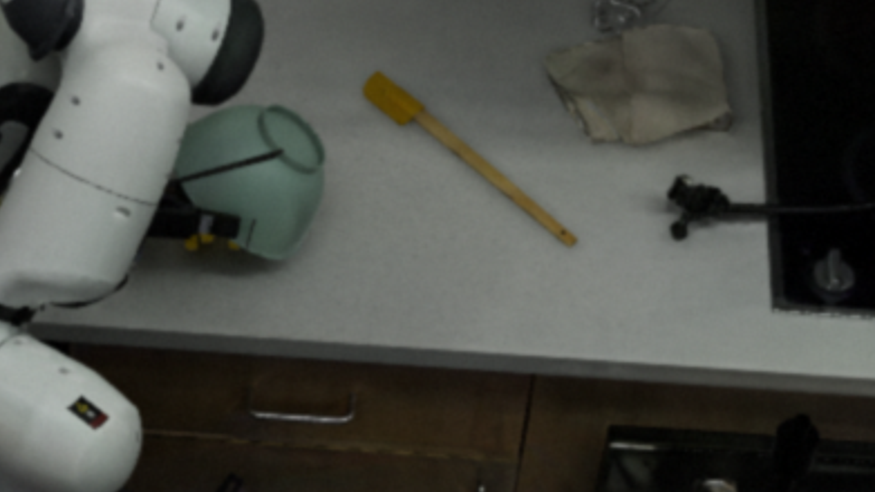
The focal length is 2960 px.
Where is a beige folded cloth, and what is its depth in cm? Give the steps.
Position in the image: (665, 92)
Opposite edges: (559, 100), (725, 71)
Apparent span = sqrt((725 - 559)**2 + (100 - 71)**2) = 169 px
Physical span ~ 17.2 cm
Distance = focal length * physical span / apparent span = 2960 * 17.2 / 169 = 301.3 cm
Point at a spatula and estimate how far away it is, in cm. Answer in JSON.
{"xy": [399, 110], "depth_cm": 300.8}
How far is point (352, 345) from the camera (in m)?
2.83
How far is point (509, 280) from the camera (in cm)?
288.6
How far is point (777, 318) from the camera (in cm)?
287.0
